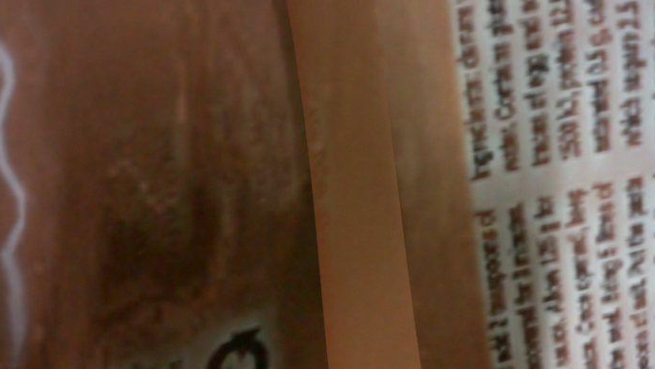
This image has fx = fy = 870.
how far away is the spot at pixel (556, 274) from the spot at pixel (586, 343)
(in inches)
0.3 in
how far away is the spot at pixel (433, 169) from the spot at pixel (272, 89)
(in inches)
0.8 in
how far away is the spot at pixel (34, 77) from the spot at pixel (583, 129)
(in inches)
2.0 in
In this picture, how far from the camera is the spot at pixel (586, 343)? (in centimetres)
Somewhere near 8.9 cm.
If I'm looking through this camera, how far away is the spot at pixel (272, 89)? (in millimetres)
Maybe 69 mm.
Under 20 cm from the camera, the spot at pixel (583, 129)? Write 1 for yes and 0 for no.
1
